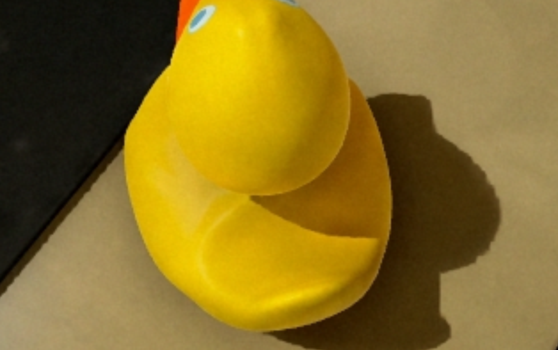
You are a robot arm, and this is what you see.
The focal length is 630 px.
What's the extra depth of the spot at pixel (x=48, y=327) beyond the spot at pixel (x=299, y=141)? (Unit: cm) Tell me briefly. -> Just about 4.5 cm.
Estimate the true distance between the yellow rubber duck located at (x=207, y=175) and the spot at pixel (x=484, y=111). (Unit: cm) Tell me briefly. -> Around 9.1 cm.
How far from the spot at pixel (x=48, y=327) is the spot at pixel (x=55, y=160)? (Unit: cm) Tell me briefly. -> About 4.3 cm.
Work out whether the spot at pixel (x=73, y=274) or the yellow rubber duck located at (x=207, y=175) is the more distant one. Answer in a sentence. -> It would be the spot at pixel (x=73, y=274).
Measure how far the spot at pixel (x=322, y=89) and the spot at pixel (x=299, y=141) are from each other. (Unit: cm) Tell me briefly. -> approx 1.0 cm
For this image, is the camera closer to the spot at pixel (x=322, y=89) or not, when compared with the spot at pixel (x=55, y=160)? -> yes
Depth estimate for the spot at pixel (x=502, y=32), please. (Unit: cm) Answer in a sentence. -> Its depth is about 18.3 cm.
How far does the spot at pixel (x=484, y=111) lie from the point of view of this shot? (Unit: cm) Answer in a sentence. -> That's 17.4 cm.
